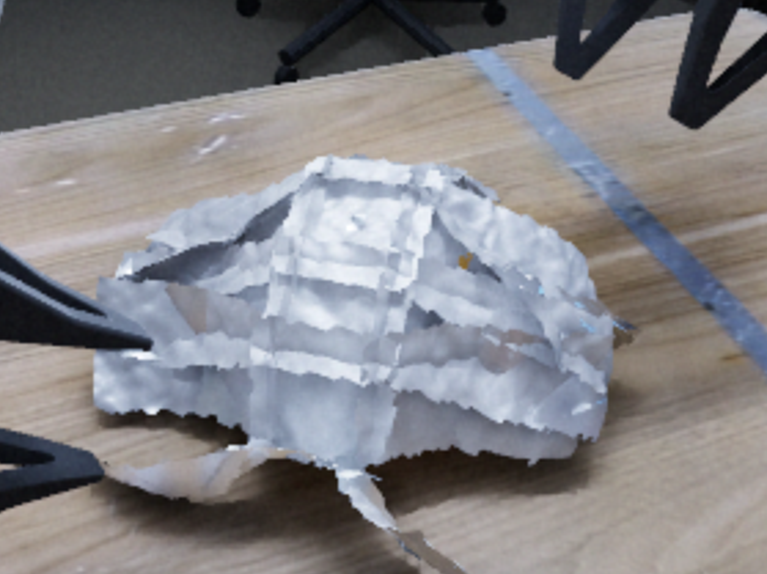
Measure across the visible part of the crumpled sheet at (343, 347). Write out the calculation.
Physical span ≈ 21.2 cm
Endpoints: (123, 254), (577, 447)
Span in pixels = √((577 - 123)² + (447 - 254)²) = 493 px
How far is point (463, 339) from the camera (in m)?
0.383
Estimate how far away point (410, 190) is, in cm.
38.5
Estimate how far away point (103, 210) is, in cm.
53.8
